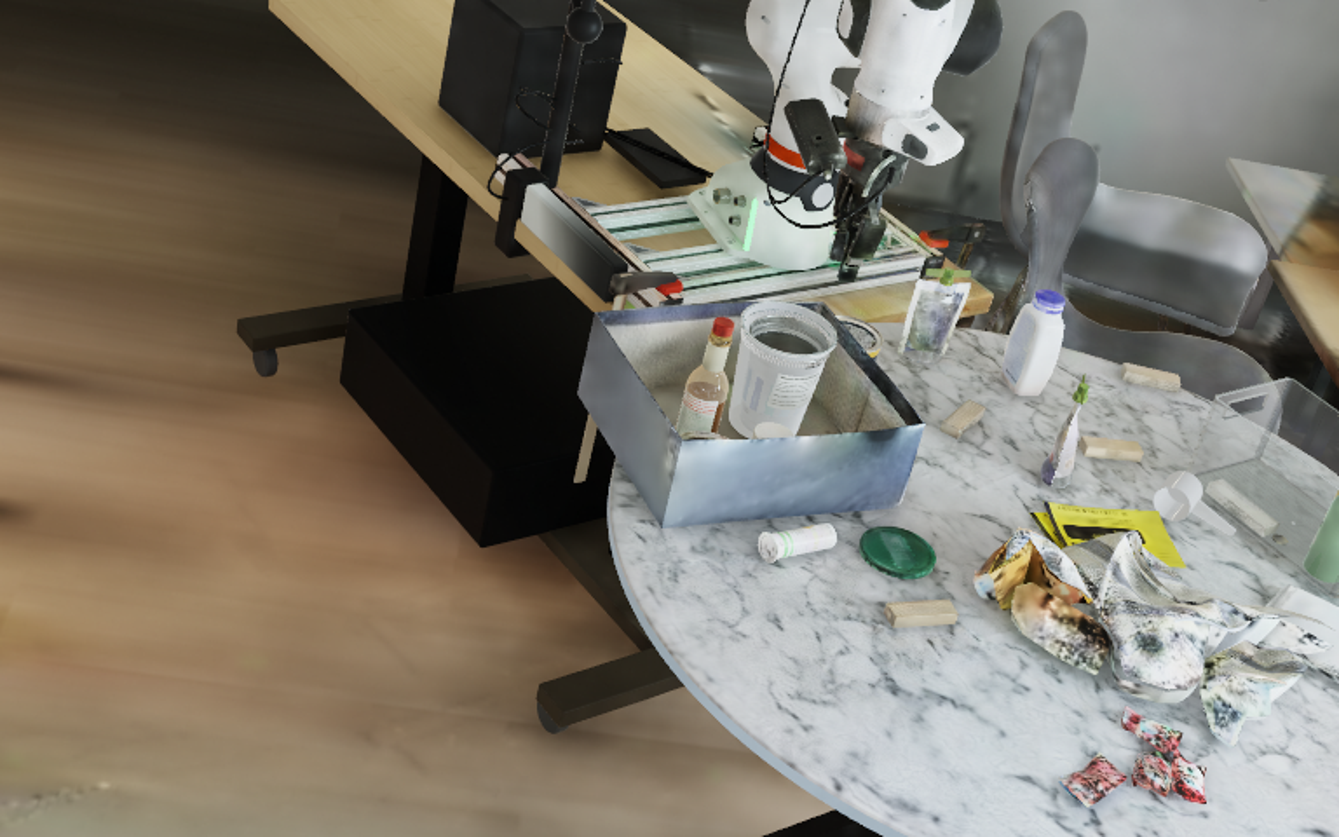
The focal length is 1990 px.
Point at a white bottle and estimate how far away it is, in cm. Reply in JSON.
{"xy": [1029, 356], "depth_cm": 253.9}
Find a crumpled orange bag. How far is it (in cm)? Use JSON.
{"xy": [1010, 571], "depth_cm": 213.6}
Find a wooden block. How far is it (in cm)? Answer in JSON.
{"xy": [910, 618], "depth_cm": 210.9}
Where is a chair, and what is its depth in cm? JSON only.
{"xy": [1177, 250], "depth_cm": 377.3}
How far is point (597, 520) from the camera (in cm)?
327.1
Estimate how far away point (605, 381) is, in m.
2.289
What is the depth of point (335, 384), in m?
3.634
